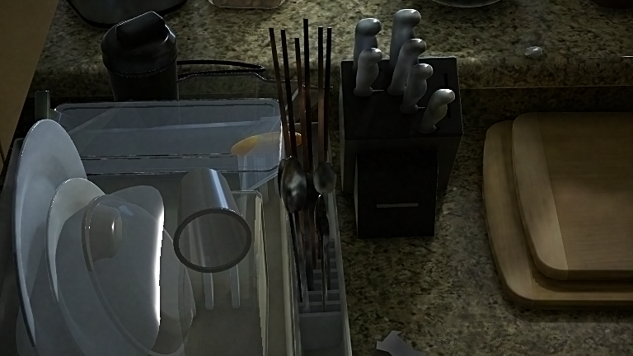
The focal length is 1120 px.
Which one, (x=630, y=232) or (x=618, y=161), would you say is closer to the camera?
(x=630, y=232)

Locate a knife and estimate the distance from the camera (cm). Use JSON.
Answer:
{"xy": [400, 80], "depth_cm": 125.2}

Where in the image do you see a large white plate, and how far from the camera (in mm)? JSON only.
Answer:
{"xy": [35, 181], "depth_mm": 1119}

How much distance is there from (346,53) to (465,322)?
0.418m

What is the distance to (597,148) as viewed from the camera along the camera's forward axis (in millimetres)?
1459

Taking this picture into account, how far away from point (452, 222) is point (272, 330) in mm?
294

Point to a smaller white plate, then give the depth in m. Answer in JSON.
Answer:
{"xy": [78, 188], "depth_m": 1.166}

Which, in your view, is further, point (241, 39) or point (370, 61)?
point (241, 39)

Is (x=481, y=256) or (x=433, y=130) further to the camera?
(x=481, y=256)

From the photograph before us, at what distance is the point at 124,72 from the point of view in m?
1.362

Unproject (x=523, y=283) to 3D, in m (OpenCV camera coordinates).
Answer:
(0.240, 0.123, 1.300)

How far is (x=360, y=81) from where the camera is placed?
1250 millimetres

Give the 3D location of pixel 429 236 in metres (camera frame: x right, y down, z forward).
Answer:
(0.139, 0.073, 1.388)

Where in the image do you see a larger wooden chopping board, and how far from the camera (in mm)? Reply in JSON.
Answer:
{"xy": [543, 297], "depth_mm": 1283}

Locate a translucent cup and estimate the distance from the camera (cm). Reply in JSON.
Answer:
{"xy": [215, 217], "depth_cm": 115.0}

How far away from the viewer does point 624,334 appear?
4.127 ft

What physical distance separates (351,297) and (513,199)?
25.5 centimetres

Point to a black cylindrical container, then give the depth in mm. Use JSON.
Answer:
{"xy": [154, 52], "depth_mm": 1354}

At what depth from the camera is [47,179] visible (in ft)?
3.788

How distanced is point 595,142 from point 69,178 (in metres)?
0.685

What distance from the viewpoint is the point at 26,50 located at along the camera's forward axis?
25.32 inches

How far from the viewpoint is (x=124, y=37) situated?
134.9 cm

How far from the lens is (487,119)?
154.3 centimetres
